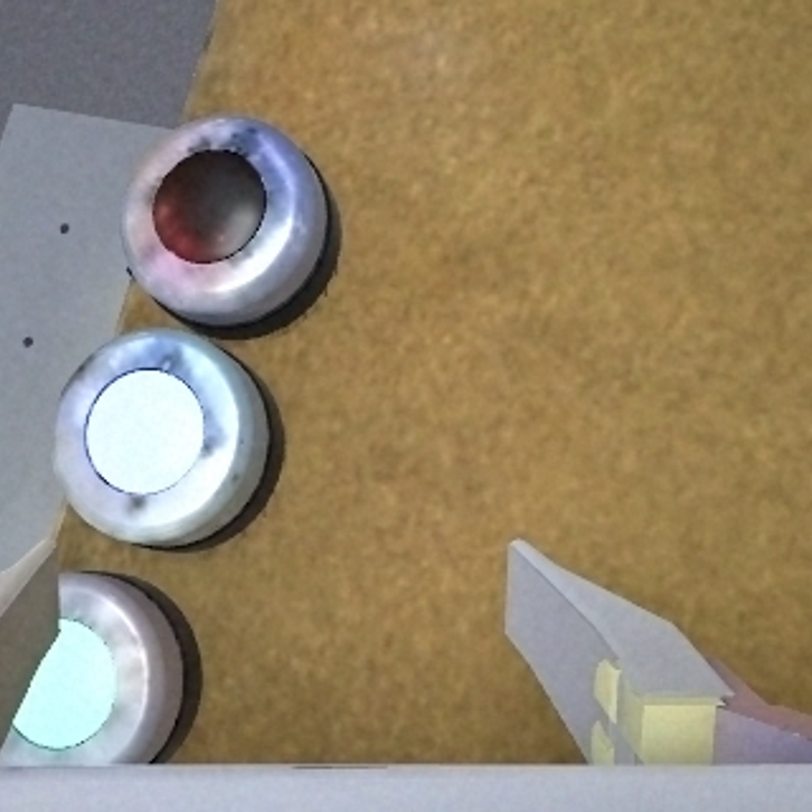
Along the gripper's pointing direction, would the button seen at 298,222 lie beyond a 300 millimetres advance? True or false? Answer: False.
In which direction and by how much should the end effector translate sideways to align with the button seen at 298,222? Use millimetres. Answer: Right by 9 millimetres.
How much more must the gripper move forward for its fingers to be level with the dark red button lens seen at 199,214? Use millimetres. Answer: 168 millimetres.
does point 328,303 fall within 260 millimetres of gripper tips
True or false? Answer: True.
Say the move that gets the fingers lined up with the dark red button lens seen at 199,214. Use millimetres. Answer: Left by 23 millimetres, then up by 67 millimetres.
